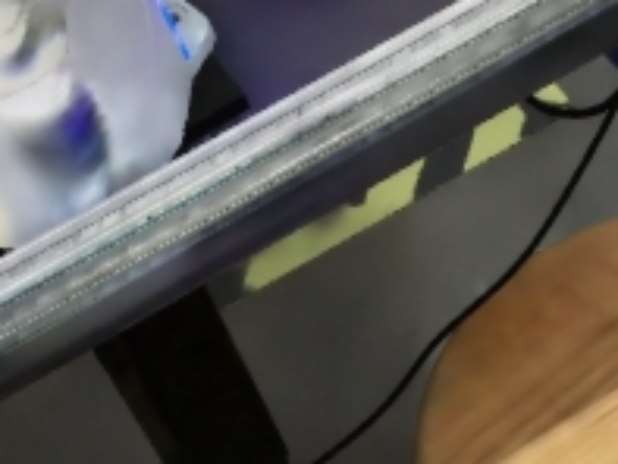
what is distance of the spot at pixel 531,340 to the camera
114.6 centimeters
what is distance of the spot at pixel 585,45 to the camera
93.6 centimeters
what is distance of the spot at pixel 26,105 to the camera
85.1 centimeters
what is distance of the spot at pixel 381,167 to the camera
92.4 centimeters
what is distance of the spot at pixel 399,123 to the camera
91.1 centimeters
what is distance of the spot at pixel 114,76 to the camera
87.5 centimeters
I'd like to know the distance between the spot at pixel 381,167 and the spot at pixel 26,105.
17.3 centimeters
